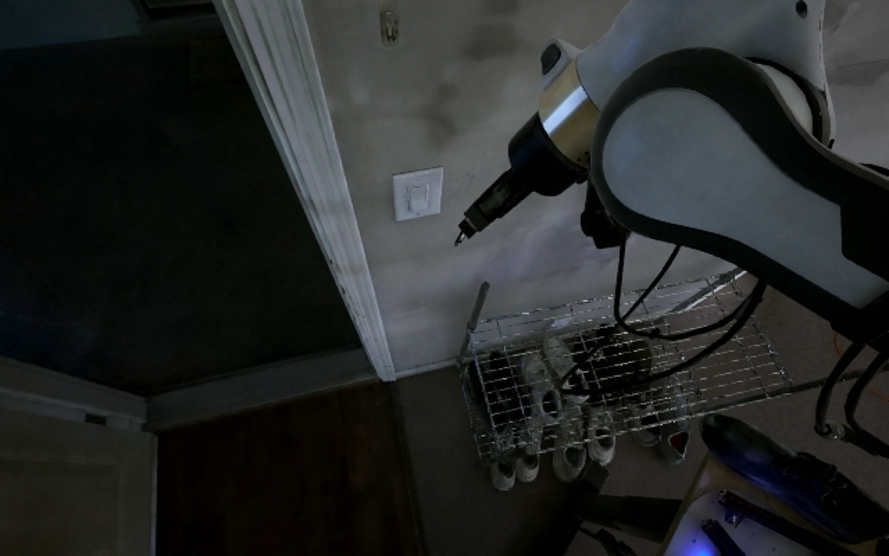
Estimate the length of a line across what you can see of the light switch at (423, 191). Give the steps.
True size ≈ 7.7 cm
Endpoints: (394, 197), (441, 189)
Size in pixels = sqrt((441 - 394)^2 + (197 - 189)^2) = 48 px
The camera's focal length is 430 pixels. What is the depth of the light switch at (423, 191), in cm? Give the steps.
Depth = focal length * true size / size in pixels = 430 * 7.7 / 48 = 69.0 cm
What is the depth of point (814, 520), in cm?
78.5
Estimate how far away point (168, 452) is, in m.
1.65
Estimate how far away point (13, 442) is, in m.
1.04
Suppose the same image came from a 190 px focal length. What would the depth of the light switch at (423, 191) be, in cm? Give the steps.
Depth = focal length * true size / size in pixels = 190 * 7.7 / 48 = 30.5 cm
